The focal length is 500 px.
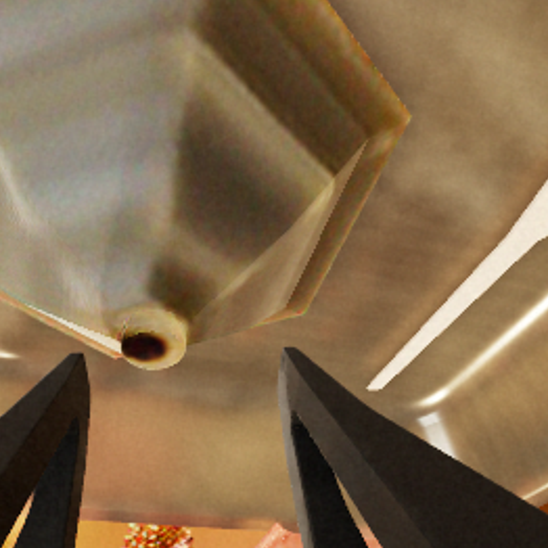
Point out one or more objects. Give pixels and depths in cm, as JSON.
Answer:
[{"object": "hexagonal ornament", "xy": [120, 28], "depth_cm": 11.1}]

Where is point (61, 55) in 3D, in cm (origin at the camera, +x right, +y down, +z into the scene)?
(-4.9, -4.8, 11.2)

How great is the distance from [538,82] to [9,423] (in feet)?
0.549

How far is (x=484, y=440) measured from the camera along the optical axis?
252 millimetres

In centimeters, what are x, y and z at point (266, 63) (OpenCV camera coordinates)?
(-0.5, -4.8, 12.7)

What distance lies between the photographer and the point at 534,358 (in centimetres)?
23.8

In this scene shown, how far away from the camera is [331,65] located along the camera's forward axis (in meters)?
0.138

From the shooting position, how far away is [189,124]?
114 mm

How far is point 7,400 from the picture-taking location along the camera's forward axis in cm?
19.8

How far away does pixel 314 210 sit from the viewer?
0.484 ft

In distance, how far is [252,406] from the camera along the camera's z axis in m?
0.249

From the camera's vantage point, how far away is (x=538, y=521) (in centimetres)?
5.8
